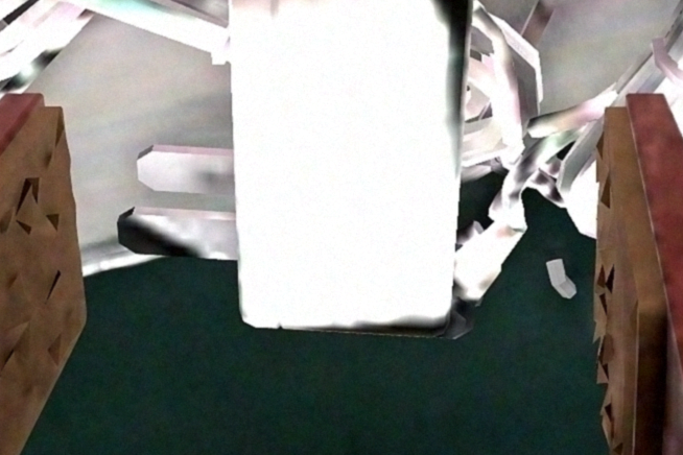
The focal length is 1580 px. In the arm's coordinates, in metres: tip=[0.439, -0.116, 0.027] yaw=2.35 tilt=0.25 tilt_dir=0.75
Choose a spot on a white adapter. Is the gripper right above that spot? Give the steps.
White adapter: at (313, 110)
Spot straight below the gripper: (358, 73)
Offset right in the picture ≈ -0.006 m
Offset up in the picture ≈ -0.004 m
Picture right, in the arm's axes = (cos(yaw), sin(yaw)) = (cos(2.35), sin(2.35)) = (-0.703, 0.711)
Picture up, in the arm's axes = (-sin(yaw), cos(yaw)) = (-0.711, -0.703)
Move = offset right × picture right + offset up × picture up = -0.006 × (-0.703, 0.711) + (-0.004) × (-0.711, -0.703) = (0.007, -0.001) m
Goal = tip + move = (0.439, -0.116) + (0.007, -0.001) = (0.446, -0.117) m
Length of the move = √(0.007² + (-0.001)²) = 0.007 m
Lined up (within 0.02 m)? 0.007 < 0.02, so yes
